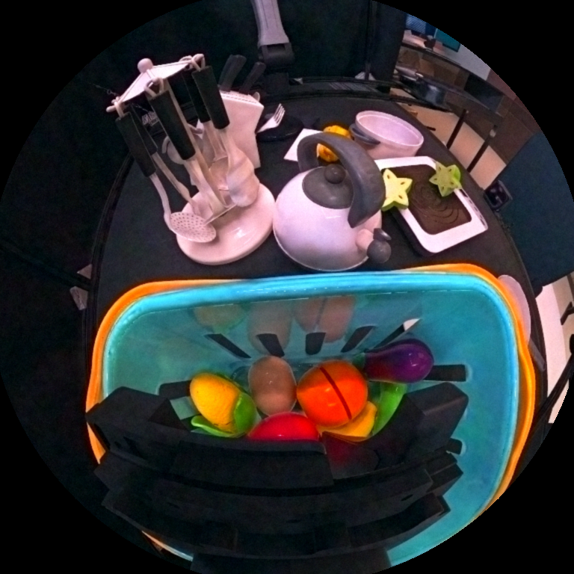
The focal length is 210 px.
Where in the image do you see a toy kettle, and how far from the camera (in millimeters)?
(362,236), 167 millimeters

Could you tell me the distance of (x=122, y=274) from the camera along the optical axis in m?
0.242

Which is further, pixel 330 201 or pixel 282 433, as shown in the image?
pixel 330 201

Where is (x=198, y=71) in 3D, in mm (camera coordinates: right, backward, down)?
(-60, -74, -146)

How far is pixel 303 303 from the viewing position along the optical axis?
0.083 meters

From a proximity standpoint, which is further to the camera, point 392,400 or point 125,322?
point 392,400

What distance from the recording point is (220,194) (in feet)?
0.690

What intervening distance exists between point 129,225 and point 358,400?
1.318 feet

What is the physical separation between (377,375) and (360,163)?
15.7 cm

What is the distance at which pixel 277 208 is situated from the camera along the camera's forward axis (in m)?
0.195

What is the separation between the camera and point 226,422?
0.129 metres

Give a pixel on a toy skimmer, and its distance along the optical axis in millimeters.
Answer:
[183, 224], 202 millimeters

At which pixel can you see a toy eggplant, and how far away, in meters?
(413, 369), 0.117 meters

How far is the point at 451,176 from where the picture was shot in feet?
0.582

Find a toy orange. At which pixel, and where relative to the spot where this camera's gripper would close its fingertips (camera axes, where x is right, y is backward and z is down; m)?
(316, 390), offset (0.023, -0.009, -0.038)

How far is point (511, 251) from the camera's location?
208 millimetres

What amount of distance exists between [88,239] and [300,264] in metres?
0.377

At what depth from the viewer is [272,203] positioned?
0.792 ft

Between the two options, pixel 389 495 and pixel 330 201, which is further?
pixel 330 201

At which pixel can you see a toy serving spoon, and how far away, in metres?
(240, 167), 0.180 metres

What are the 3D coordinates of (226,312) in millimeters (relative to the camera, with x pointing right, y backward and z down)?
(-27, -88, 11)

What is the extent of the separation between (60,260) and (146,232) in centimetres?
15.9
